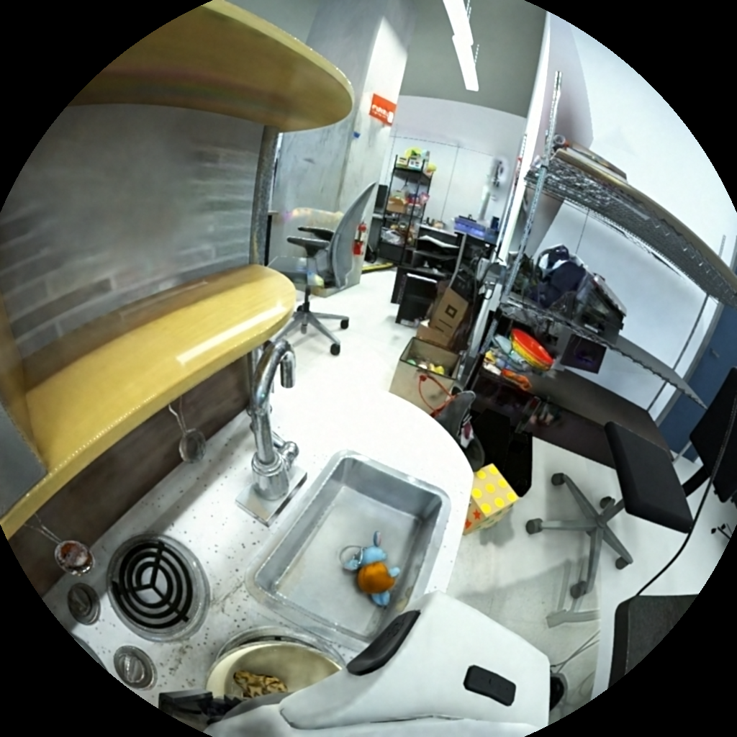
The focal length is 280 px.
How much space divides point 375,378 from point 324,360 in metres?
0.322

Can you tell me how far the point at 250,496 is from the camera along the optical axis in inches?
11.31

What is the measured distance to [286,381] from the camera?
1.010 feet

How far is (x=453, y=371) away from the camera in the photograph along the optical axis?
56.40 inches

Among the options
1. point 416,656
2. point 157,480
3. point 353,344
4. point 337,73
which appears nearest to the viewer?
point 416,656

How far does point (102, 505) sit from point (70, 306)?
23.6 centimetres

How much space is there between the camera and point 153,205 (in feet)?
0.487

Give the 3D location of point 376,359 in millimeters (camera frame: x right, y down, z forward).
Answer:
(48, -57, 1742)

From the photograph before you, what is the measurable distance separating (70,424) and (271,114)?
0.280 m

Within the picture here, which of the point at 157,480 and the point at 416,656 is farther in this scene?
the point at 157,480

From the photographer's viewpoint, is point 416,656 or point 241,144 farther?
point 241,144

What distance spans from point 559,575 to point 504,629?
1.175m

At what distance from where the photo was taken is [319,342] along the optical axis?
1.787 meters

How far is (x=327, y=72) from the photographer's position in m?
0.091

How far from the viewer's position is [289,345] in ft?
0.888

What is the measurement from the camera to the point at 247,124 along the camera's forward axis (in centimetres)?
18.0

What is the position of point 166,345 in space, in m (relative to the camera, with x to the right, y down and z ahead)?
(-0.119, -0.014, 0.132)
